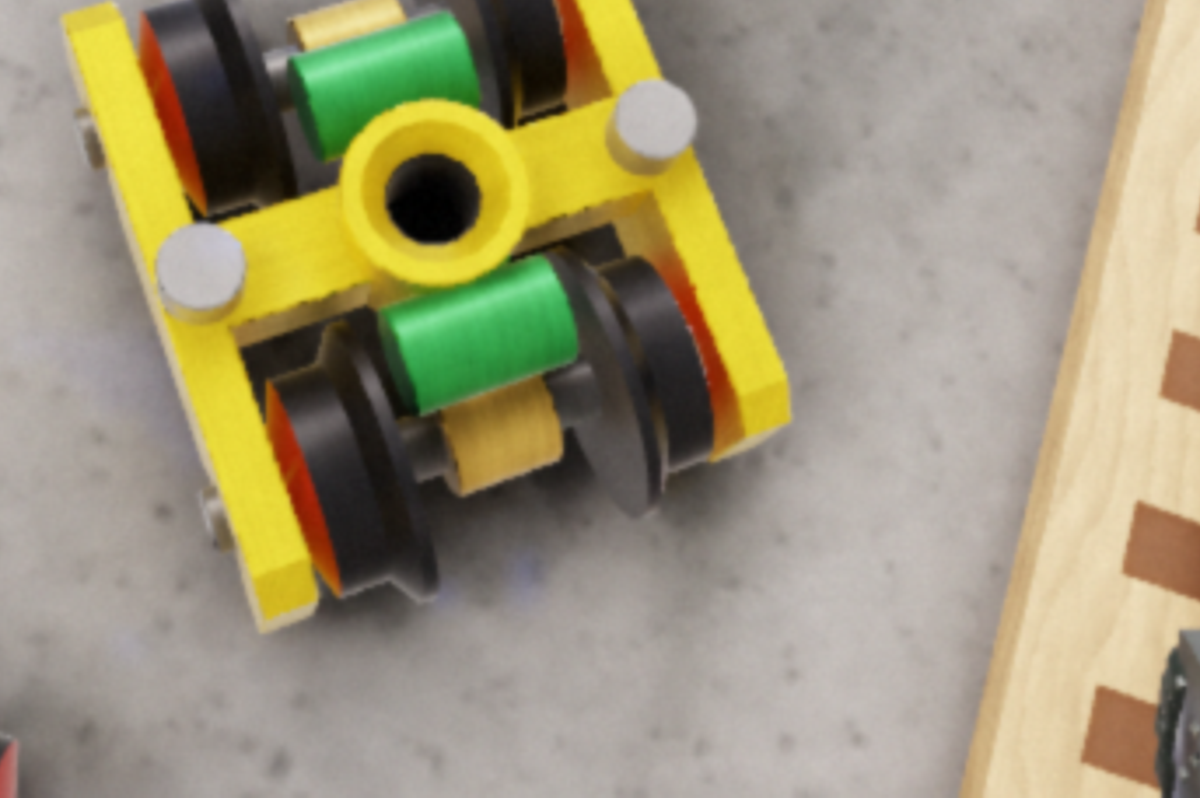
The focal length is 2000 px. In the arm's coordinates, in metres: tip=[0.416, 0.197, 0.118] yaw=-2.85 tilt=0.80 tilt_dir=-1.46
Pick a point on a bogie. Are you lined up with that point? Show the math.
Bogie: pixel (362, 75)
Where the gripper would land if it went straight down: (322, 765)
Error right in the picture ~ 0.000 m
Error up in the picture ~ 0.068 m
Picture right, in the arm's axes = (cos(yaw), sin(yaw)) = (cos(-2.85), sin(-2.85)) = (-0.958, -0.287)
Picture up, in the arm's axes = (-sin(yaw), cos(yaw)) = (0.287, -0.958)
Move = error right * picture right + error up * picture up = 0.000 * (-0.958, -0.287) + 0.068 * (0.287, -0.958) = (0.020, -0.065) m
Target = tip + move = (0.416, 0.197) + (0.020, -0.065) = (0.436, 0.132) m
Distance to move = sqrt(0.020**2 + (-0.065)**2) = 0.068 m
Lined up (within 0.02 m)? 0.068 >= 0.02, so no
